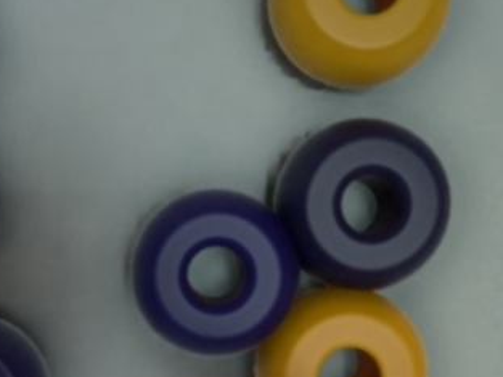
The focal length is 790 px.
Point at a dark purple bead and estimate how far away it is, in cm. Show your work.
Position in the image: (323, 247)
Opposite edges: (328, 125), (401, 280)
Size in the image = sqrt((401 - 328)^2 + (280 - 125)^2) = 171 px
Real size ≈ 3.0 cm
Depth = focal length * real size / size in the image = 790 * 3.0 / 171 = 13.9 cm
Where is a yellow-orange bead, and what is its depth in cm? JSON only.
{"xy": [399, 356], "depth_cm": 13.6}
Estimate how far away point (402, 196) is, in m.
0.13
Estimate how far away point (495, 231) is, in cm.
15.3
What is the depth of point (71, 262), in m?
0.15
